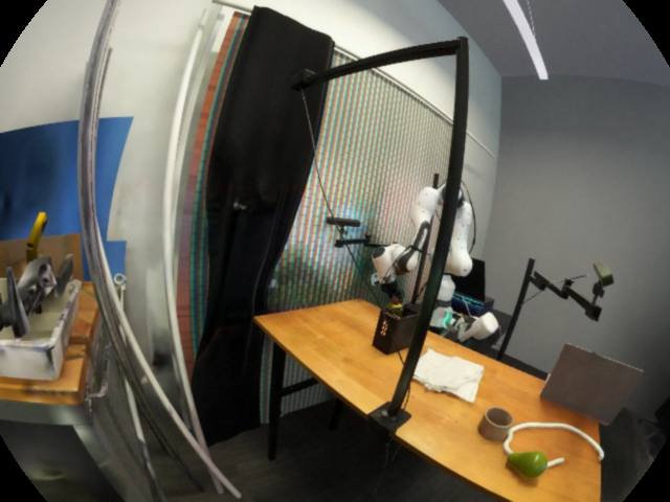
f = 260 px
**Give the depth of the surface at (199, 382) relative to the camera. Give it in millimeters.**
948 mm.

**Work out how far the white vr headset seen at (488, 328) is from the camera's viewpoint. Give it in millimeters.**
940 mm.

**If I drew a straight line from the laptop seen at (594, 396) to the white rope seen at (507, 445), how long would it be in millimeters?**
372 mm.

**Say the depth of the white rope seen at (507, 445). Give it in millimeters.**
396 mm.

